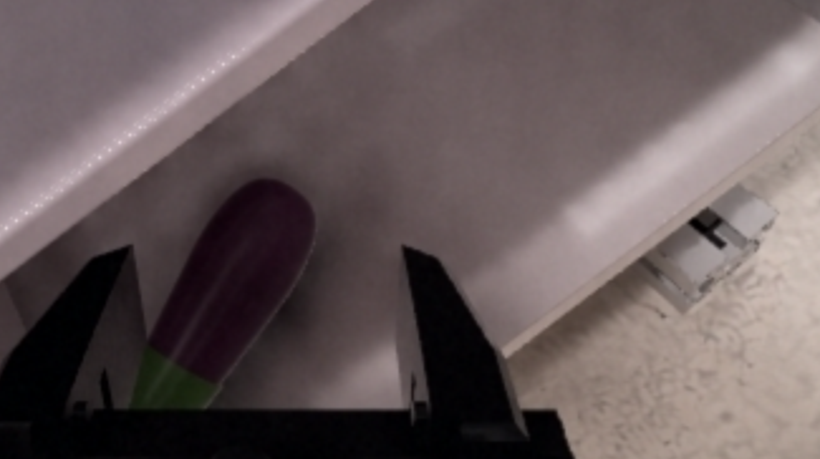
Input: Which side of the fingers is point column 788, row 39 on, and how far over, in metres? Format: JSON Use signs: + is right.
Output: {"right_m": 0.138}
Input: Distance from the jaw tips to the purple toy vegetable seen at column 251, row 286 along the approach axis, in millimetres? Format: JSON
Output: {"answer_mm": 30}
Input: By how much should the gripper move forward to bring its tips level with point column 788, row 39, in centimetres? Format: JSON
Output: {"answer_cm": 7.3}
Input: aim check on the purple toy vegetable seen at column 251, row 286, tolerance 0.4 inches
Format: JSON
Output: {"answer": false}
